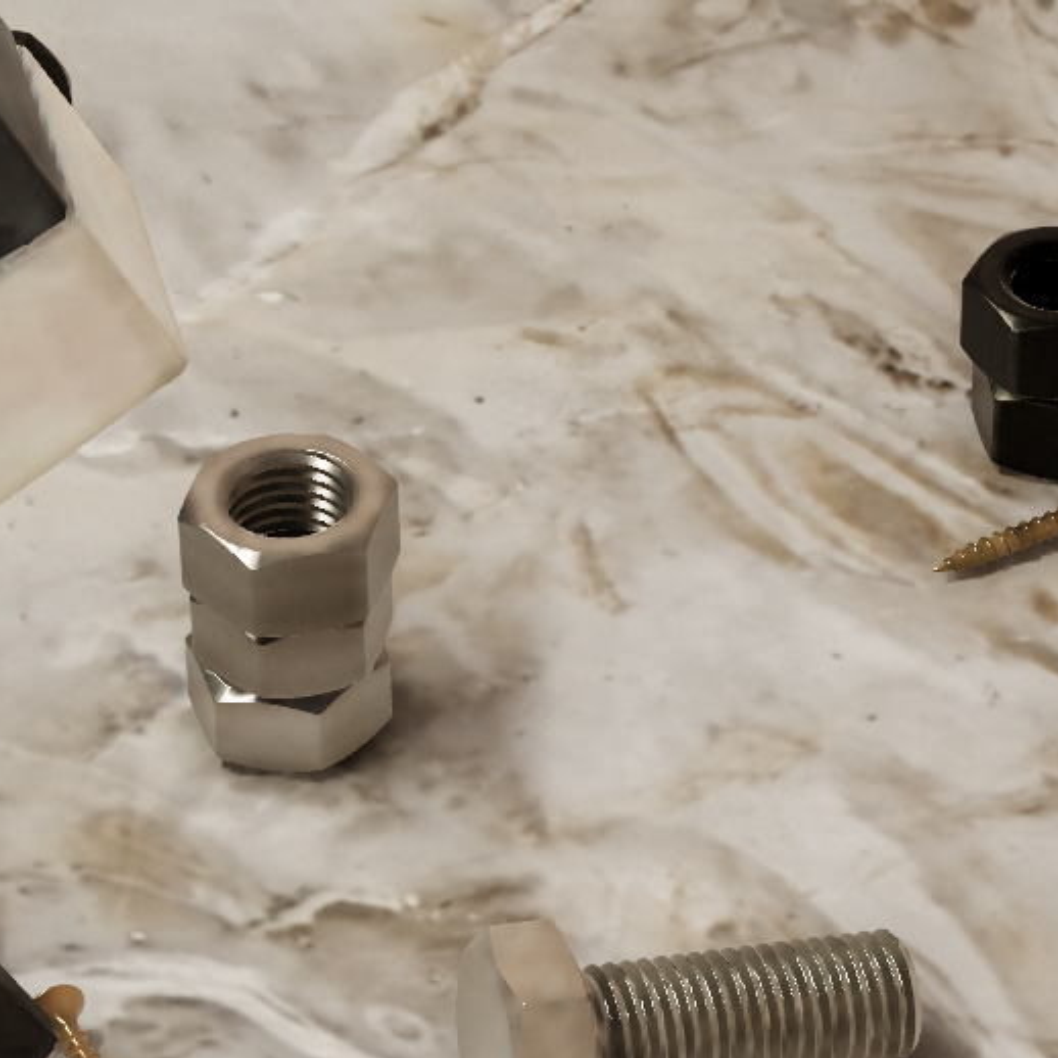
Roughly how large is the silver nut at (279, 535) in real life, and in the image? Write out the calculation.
Actual size: about 2.6 cm
Endpoints: (178, 535), (399, 535)
Size in pixels = 399 - 178 = 221 px
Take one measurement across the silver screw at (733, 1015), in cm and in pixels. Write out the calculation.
Actual size: about 5.2 cm
Endpoints: (459, 1050), (919, 992)
Size in pixels = sqrt((919 - 459)^2 + (1050 - 992)^2) = 464 px
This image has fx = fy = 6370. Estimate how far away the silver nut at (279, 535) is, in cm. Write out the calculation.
Depth = focal length * actual size / size in pixels = 6370 * 2.6 / 221 = 74.9 cm
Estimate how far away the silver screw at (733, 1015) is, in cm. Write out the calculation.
Depth = focal length * actual size / size in pixels = 6370 * 5.2 / 464 = 71.4 cm
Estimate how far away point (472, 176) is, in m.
0.85
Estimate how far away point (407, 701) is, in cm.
76.8
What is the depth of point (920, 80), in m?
0.86
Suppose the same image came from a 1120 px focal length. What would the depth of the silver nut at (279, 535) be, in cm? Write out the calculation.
Depth = focal length * actual size / size in pixels = 1120 * 2.6 / 221 = 13.2 cm
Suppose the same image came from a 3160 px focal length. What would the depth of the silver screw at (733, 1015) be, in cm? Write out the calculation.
Depth = focal length * actual size / size in pixels = 3160 * 5.2 / 464 = 35.4 cm
